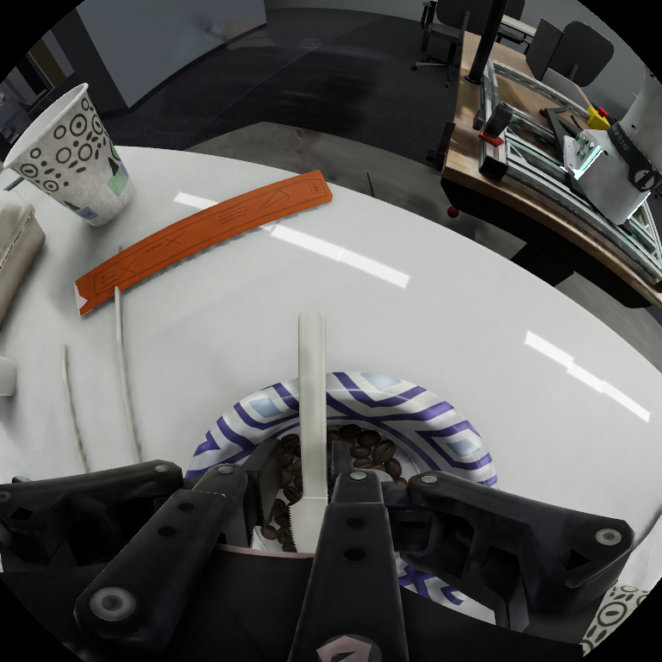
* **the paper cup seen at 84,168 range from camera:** 5.2 inches
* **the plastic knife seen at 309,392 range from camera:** 4.4 inches
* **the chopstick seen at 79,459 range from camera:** 5.2 inches
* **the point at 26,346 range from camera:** 6.3 inches
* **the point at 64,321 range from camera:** 6.6 inches
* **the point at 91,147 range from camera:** 5.0 inches
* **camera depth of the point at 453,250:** 7.0 inches
